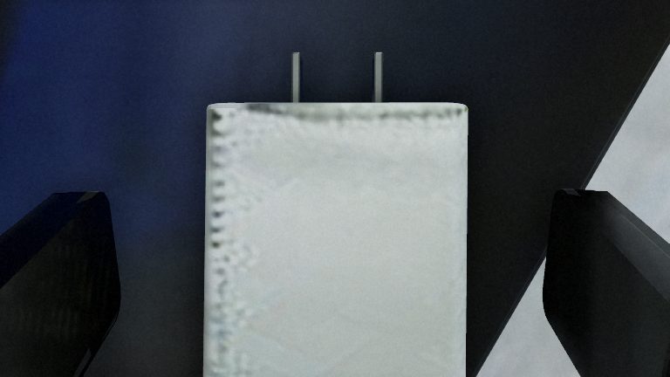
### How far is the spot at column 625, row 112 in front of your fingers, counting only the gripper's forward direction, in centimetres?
1.0

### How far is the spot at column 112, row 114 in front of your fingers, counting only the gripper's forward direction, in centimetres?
1.2

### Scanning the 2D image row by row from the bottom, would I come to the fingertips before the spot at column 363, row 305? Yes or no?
No.

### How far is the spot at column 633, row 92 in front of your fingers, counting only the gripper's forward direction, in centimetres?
1.0

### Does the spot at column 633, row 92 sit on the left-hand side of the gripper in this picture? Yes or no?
No.

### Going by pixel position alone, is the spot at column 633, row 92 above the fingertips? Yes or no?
Yes.

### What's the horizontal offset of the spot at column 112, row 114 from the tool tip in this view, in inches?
left by 1.5

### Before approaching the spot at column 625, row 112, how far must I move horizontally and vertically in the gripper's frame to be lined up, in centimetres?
right by 5.1, then up by 1.8

